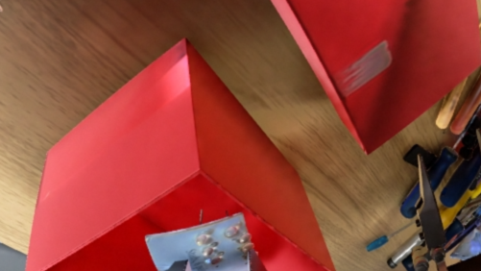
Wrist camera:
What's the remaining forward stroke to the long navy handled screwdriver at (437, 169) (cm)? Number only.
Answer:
10.0
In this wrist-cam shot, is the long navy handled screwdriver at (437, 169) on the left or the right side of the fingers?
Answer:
right
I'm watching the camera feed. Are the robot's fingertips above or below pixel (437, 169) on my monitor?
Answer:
below
